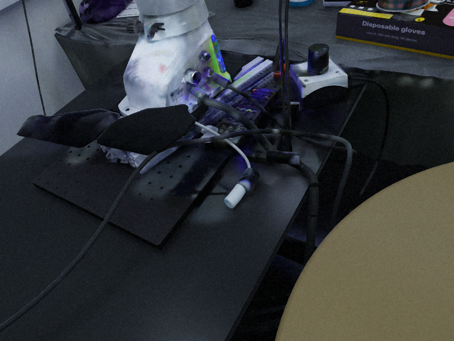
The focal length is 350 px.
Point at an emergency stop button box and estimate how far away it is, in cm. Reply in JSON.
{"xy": [314, 87], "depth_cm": 61.0}
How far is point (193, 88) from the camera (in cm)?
58.0
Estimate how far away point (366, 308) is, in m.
0.365
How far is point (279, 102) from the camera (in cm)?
64.7
